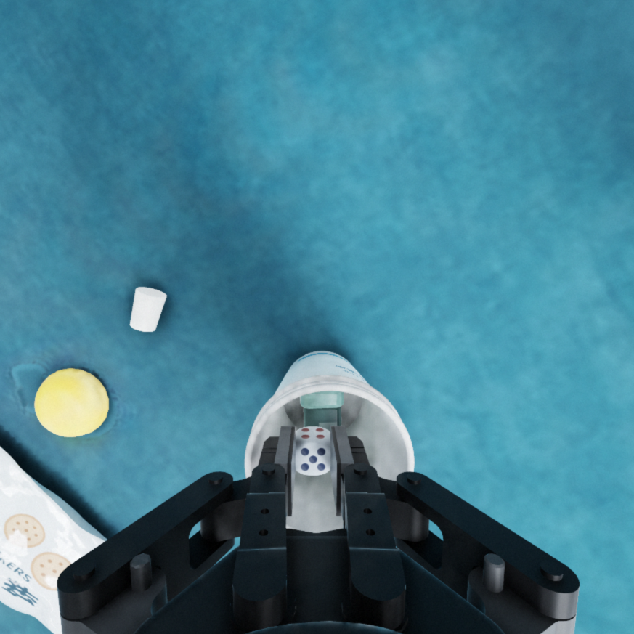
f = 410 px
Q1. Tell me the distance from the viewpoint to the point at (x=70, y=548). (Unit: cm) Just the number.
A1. 26.8

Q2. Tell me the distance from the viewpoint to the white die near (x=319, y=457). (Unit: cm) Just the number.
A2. 19.1

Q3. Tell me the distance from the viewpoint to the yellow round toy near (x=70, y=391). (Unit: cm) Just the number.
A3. 25.7

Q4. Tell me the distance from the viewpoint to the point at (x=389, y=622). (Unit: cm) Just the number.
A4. 8.8

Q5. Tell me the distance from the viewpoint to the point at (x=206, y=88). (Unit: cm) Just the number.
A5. 24.7

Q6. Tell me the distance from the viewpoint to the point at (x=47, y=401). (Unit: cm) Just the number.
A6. 25.6

